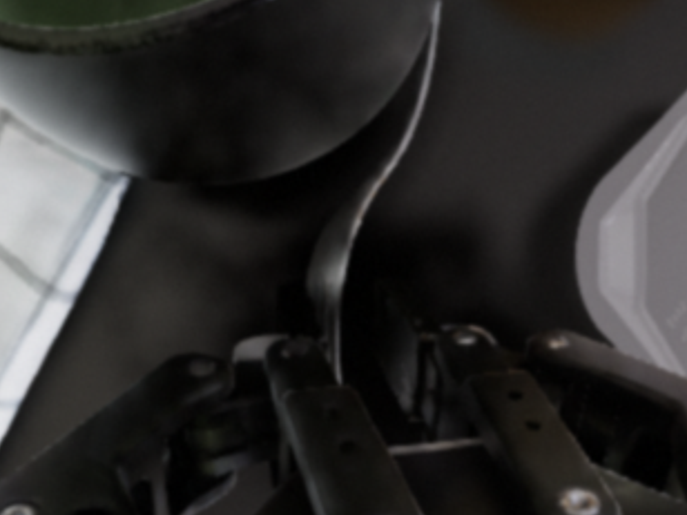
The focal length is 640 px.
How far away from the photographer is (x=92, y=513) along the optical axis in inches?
2.99

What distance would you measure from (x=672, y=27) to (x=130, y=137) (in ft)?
0.573

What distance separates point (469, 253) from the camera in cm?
18.0

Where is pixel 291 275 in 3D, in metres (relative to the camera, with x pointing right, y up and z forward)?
(-0.015, -0.005, 0.179)

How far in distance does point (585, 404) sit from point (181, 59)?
10.4cm

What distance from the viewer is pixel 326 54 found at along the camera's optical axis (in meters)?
0.088

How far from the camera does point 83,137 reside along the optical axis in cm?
9.8

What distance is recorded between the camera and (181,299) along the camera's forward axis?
17.8 cm

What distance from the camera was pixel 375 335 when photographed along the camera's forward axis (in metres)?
0.173

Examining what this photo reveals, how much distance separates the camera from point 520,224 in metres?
0.180

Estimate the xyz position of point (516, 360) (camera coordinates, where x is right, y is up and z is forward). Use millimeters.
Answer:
(37, -22, 133)

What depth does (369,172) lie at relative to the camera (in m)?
0.180

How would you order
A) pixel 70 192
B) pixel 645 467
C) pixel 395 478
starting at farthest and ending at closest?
pixel 70 192 → pixel 645 467 → pixel 395 478

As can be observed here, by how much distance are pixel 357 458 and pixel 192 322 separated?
4.14 inches

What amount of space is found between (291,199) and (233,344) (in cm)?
4.4

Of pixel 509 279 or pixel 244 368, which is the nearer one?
pixel 244 368

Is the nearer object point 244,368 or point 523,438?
point 523,438
